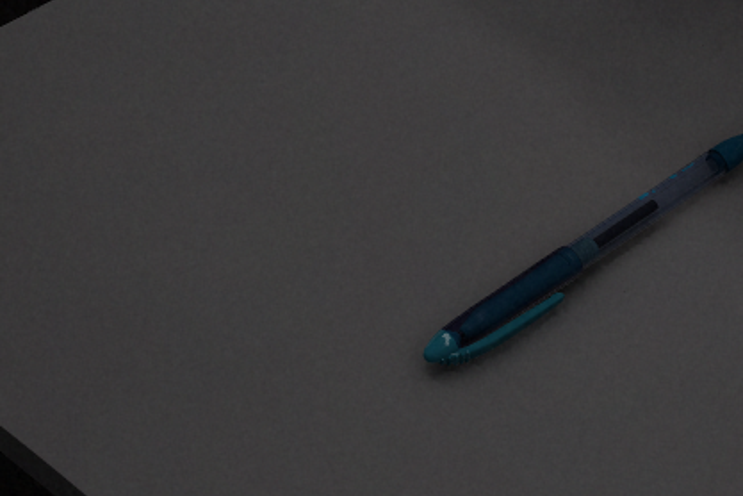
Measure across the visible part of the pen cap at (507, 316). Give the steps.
Actual span ~ 1.6 cm
Edges: (491, 293), (518, 332)
Span in pixels = sqrt((518 - 491)**2 + (332 - 293)**2) = 47 px
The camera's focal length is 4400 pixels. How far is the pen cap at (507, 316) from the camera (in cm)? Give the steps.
Distance from the camera = focal length * actual span / span in pixels = 4400 * 1.6 / 47 = 149.8 cm
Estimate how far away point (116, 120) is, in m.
1.601
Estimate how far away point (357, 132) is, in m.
1.584
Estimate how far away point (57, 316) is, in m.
1.525
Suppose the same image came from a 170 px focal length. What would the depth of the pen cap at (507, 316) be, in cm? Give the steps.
Distance from the camera = focal length * actual span / span in pixels = 170 * 1.6 / 47 = 5.8 cm
